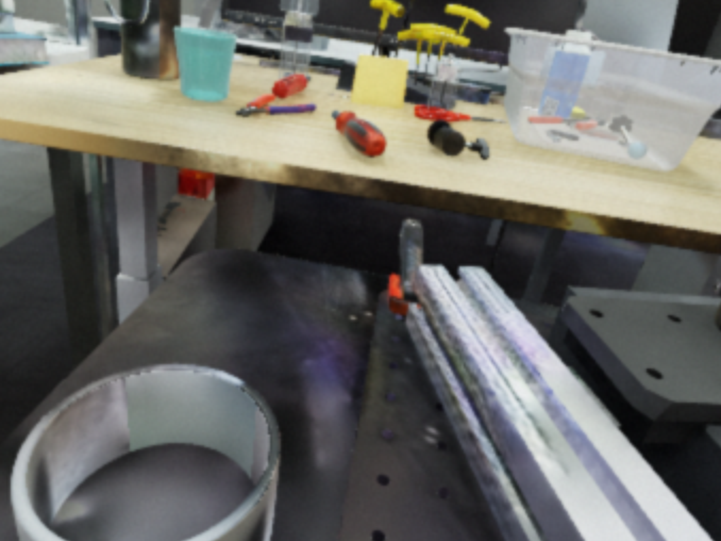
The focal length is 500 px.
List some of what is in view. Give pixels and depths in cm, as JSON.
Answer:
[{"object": "clear container", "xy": [632, 96], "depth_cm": 60.6}]

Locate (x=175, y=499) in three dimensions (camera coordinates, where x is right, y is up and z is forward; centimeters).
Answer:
(-7.6, -9.2, 20.6)

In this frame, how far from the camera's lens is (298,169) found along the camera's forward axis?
1.484ft

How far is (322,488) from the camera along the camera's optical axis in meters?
0.22

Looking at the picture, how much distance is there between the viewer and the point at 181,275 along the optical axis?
14.03 inches

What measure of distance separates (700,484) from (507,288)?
1879mm

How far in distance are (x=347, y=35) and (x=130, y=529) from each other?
38.99 inches

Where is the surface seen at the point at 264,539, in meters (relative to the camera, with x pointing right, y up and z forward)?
(-0.035, -0.096, 0.182)

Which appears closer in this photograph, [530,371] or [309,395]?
[530,371]

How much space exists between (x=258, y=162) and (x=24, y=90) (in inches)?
12.31

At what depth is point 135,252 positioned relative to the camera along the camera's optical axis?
900 millimetres

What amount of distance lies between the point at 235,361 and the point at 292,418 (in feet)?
0.18

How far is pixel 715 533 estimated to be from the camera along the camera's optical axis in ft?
0.62

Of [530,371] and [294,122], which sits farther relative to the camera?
[294,122]

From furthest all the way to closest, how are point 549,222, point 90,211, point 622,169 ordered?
point 90,211 → point 622,169 → point 549,222

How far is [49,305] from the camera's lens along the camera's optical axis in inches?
57.53

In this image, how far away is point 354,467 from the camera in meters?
0.22

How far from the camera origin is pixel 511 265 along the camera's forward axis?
7.276 ft
